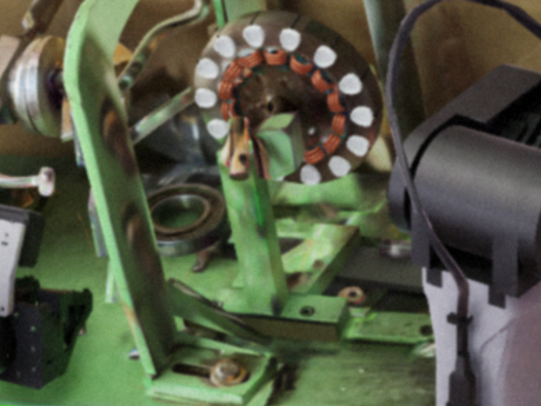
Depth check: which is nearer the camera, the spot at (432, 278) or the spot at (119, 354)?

spot at (432, 278)

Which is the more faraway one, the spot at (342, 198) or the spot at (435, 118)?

spot at (342, 198)

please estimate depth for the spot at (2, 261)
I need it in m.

1.55

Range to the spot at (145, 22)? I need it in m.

1.77

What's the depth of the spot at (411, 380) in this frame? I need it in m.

1.58

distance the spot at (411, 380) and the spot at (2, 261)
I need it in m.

0.31

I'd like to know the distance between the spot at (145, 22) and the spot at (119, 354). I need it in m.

0.29

